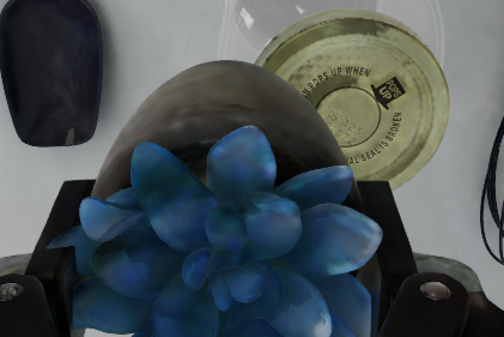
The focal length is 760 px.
The sideways correction needed to align the end effector with the dark spoon is 9.7 cm to the left.
Measured along the approach axis, the fingertips are short of the dark spoon by 23.0 cm.
